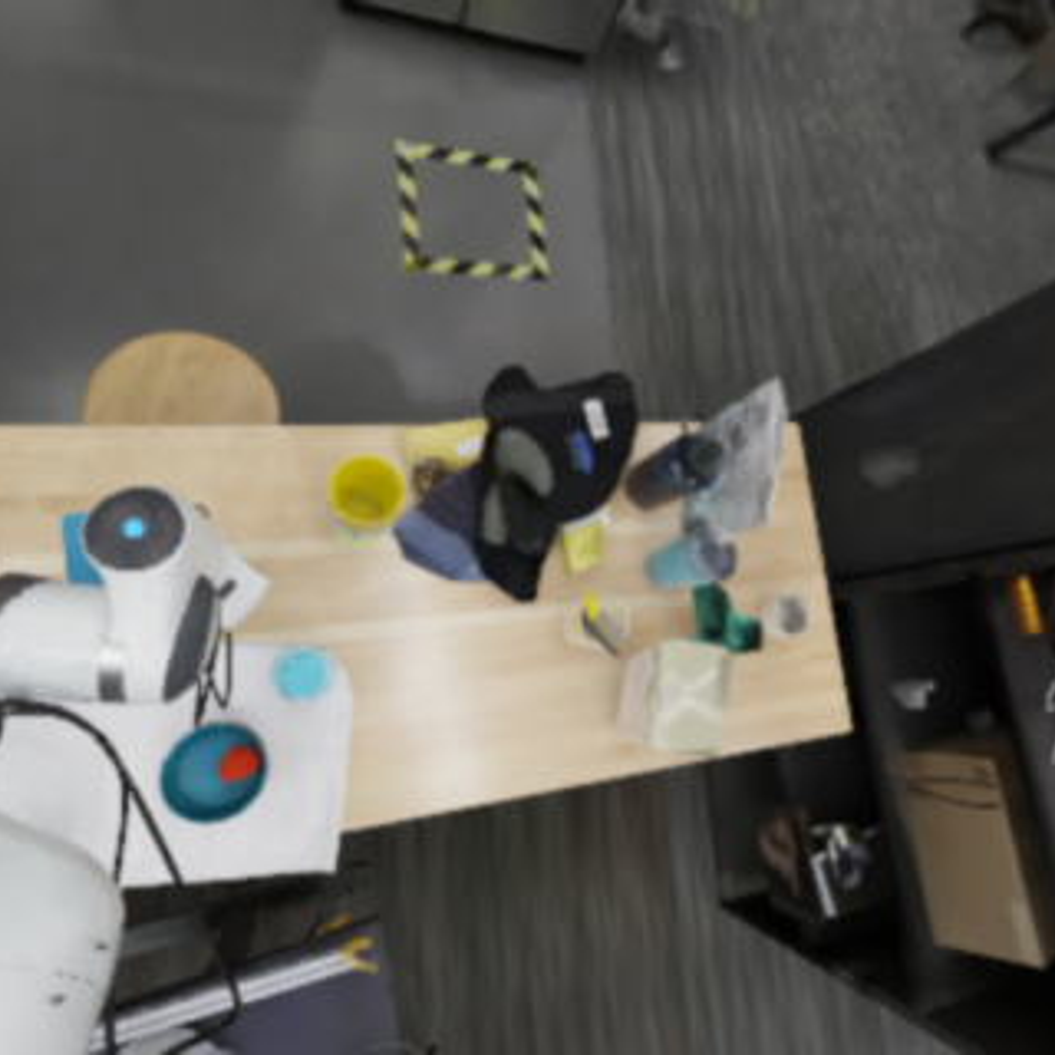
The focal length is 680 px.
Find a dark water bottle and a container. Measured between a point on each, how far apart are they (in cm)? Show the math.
Dark water bottle: pixel (664, 473), depth ≈ 105.3 cm
Container: pixel (631, 697), depth ≈ 106.9 cm
Gap across the image ≈ 35.6 cm
Depth gap = 106.9 − 105.3 = 1.6 cm
Straight-line distance = √(gap across the image² + depth gap²) = √(35.6² + 1.6²) = 35.6 cm
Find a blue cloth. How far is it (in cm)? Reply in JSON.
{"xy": [450, 522], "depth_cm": 106.3}
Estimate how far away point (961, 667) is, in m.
1.68
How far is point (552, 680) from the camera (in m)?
1.09
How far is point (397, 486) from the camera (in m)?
0.86
